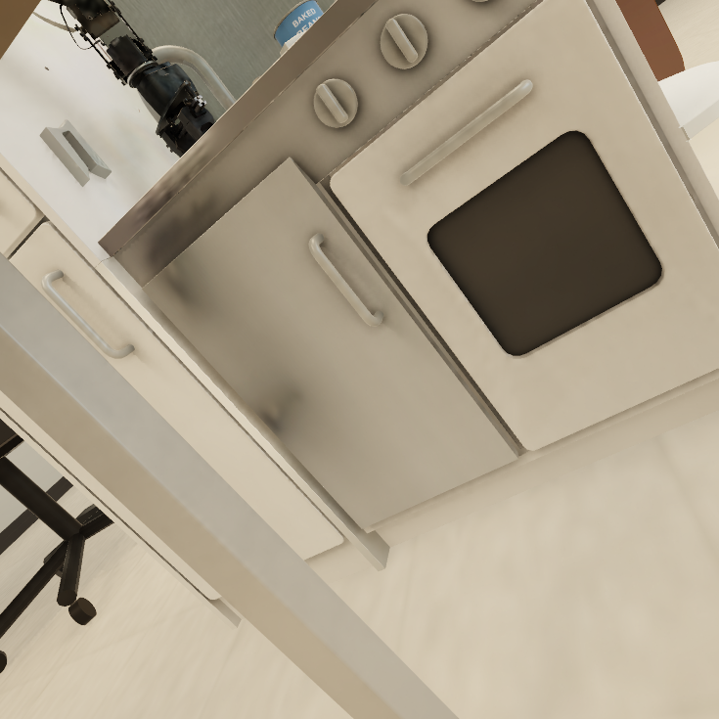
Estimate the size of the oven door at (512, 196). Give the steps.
True size ≈ 33.6 cm
Endpoints: (449, 78), (627, 408)
Apparent size = sqrt((627 - 449)^2 + (408 - 78)^2) = 375 px
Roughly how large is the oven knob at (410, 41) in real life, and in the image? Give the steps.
True size ≈ 3.6 cm
Endpoints: (380, 41), (427, 41)
Apparent size = 427 - 380 = 47 px
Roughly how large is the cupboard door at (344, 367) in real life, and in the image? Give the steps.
True size ≈ 37.1 cm
Endpoints: (216, 222), (452, 488)
Apparent size = sqrt((452 - 216)^2 + (488 - 222)^2) = 356 px
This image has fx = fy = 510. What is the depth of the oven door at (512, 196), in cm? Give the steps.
Depth = focal length * true size / apparent size = 510 * 33.6 / 375 = 45.7 cm
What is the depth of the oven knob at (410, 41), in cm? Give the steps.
Depth = focal length * true size / apparent size = 510 * 3.6 / 47 = 39.1 cm
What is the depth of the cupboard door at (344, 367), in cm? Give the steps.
Depth = focal length * true size / apparent size = 510 * 37.1 / 356 = 53.1 cm
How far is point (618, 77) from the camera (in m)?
0.37
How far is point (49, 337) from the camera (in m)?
0.23
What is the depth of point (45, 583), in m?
1.36
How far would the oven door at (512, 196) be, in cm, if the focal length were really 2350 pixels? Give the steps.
Depth = focal length * true size / apparent size = 2350 * 33.6 / 375 = 210.6 cm
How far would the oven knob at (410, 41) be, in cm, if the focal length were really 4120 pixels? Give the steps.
Depth = focal length * true size / apparent size = 4120 * 3.6 / 47 = 315.6 cm
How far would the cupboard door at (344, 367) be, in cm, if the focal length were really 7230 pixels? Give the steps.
Depth = focal length * true size / apparent size = 7230 * 37.1 / 356 = 753.5 cm
